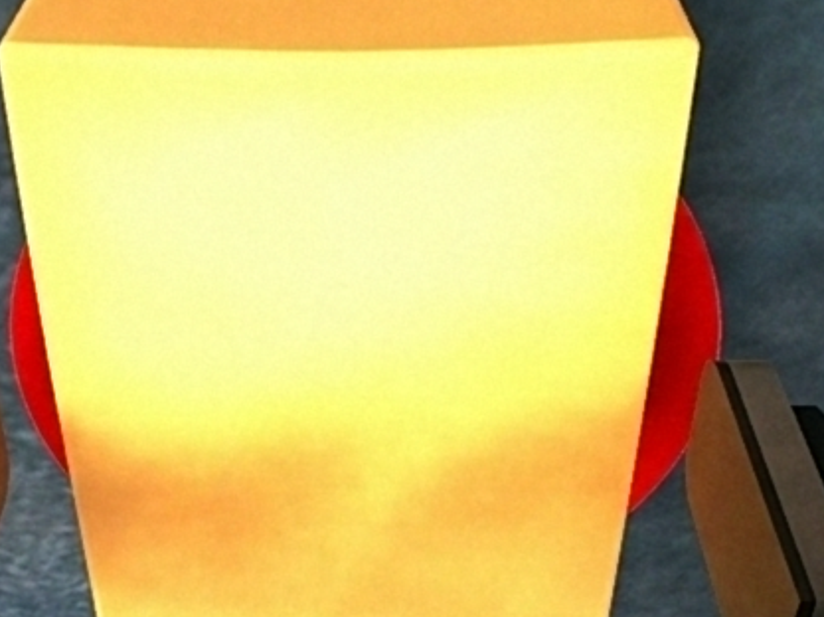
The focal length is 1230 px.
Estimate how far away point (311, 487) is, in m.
0.150
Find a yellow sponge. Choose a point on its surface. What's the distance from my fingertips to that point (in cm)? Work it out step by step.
Where the fingertips would meet: at (347, 382), depth ~ 15.5 cm
Yellow sponge: at (362, 307), depth ~ 13.4 cm
Ahead = object depth - fingertip depth = 13.4 - 15.5 = -2.1 cm
Right of the fingertips ~ 0.2 cm
Down from the fingertips ~ -1.1 cm
Distance = sqrt(ahead**2 + right**2 + down**2) = sqrt((-2.1)**2 + 0.2**2 + (-1.1)**2) = 2.4 cm
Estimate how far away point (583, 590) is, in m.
0.160
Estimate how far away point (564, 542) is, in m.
0.155
